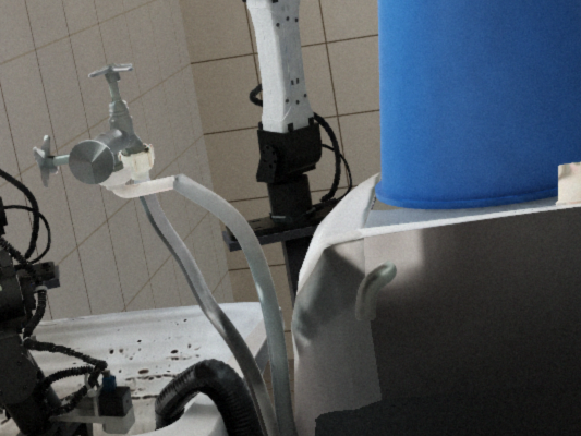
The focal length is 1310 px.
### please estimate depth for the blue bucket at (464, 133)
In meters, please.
1.39 metres.

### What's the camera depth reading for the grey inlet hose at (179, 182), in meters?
1.23 metres.

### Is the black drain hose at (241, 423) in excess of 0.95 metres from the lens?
Yep.

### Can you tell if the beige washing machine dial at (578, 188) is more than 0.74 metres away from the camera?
Yep.

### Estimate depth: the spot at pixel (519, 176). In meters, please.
1.38 metres.

